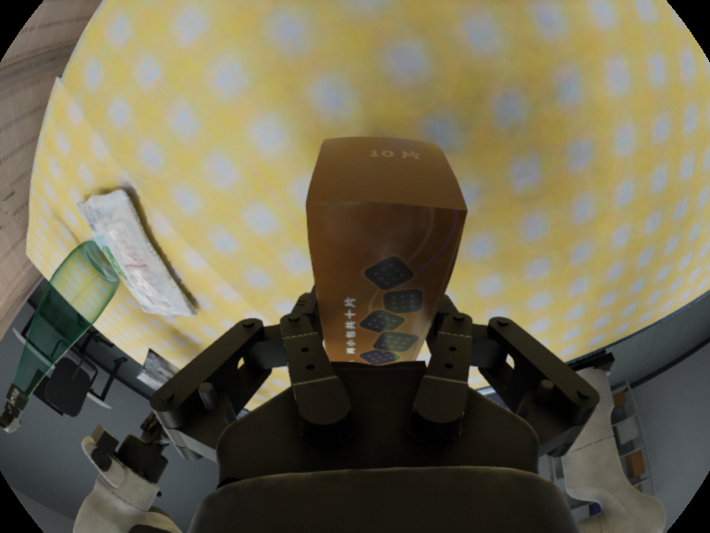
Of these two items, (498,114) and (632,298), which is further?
(632,298)

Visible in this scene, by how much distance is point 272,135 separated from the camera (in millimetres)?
187

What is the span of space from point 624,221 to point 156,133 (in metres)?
0.453

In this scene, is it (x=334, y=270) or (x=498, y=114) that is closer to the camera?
(x=334, y=270)

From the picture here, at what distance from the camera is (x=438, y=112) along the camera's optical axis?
0.166m

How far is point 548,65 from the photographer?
0.126 m

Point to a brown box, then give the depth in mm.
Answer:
(359, 237), 84 mm

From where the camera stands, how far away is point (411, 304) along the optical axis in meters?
0.108

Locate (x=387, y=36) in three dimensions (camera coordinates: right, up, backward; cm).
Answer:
(2.0, 14.3, -13.4)

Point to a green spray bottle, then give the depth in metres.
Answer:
(84,299), 0.240 metres

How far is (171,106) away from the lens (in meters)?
0.168

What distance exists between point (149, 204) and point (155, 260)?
68mm

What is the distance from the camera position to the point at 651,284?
0.792 feet

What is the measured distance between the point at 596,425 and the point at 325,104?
0.592 meters

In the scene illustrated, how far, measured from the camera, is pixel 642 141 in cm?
13.7

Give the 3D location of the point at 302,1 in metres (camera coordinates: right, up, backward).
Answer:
(-0.033, 0.166, -0.120)

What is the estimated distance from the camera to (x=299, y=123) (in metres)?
0.180

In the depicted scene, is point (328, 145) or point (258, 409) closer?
point (258, 409)

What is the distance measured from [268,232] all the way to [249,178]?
56 millimetres
